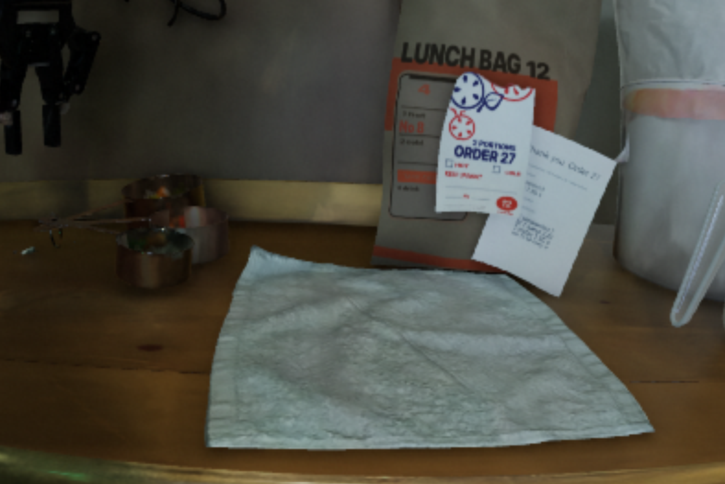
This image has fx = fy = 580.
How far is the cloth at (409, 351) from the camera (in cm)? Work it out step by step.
Physical size ≈ 22.9 cm
Edges: (217, 345), (597, 357)
Size in pixels = √((597 − 217)² + (357 − 345)²) = 380 px
Depth = focal length × physical size ÷ size in pixels = 580 × 22.9 ÷ 380 = 35.0 cm
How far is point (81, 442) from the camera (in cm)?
22.3
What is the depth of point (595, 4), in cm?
45.6
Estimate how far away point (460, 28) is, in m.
0.429
